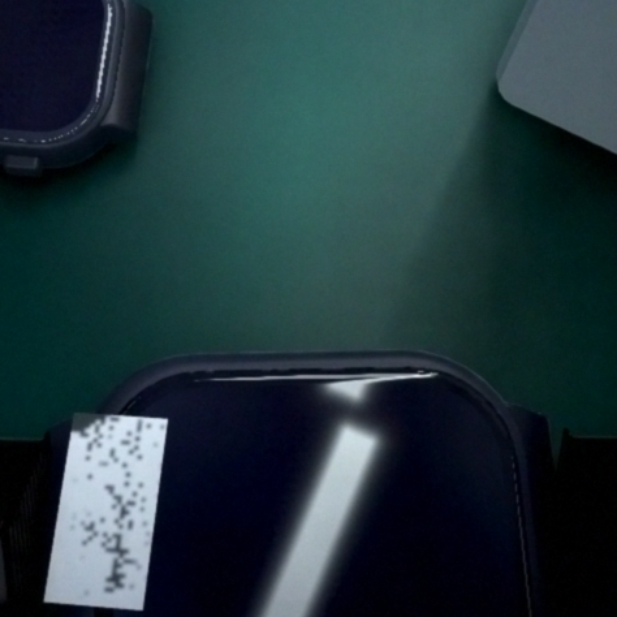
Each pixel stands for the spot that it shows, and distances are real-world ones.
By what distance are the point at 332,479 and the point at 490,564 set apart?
1.8 cm

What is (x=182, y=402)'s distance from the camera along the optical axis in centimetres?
10.2

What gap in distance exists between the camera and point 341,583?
9.7 centimetres

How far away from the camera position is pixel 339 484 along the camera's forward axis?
3.96 inches

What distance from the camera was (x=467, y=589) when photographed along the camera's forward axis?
0.322 ft

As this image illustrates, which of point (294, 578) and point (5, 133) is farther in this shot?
point (5, 133)

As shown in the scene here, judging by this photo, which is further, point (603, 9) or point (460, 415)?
point (603, 9)

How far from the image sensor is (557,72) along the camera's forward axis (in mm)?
174

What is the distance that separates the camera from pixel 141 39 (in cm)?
18.3

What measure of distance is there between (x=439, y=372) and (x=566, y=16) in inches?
3.21

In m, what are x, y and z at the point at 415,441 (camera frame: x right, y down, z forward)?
(0.011, 0.014, 0.103)

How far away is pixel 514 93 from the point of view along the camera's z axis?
0.18 meters

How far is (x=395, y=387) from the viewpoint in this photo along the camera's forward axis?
104 millimetres

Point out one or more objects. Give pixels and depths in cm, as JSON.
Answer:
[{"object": "black smartwatch", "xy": [72, 78], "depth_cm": 17.6}]

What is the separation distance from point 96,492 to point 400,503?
0.03 metres

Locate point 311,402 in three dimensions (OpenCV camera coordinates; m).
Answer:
(0.000, 0.010, 0.103)
